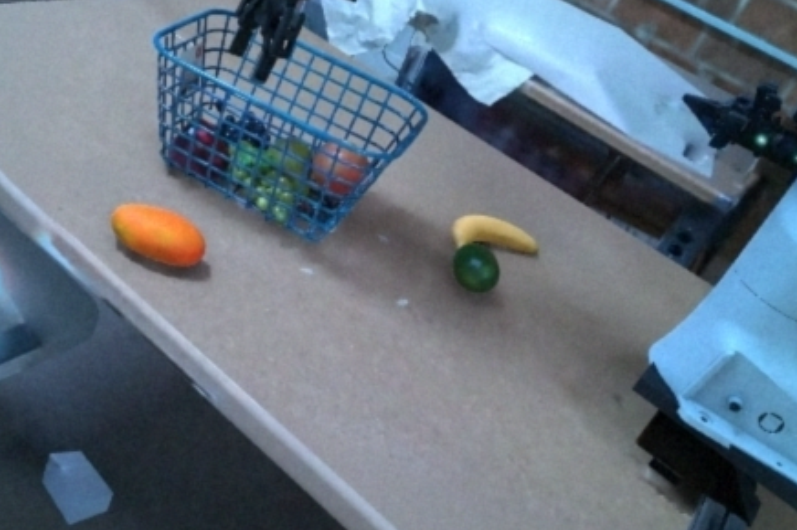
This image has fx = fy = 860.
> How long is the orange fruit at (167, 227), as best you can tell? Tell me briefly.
109 mm.
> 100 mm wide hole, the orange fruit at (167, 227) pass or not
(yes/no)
Yes.
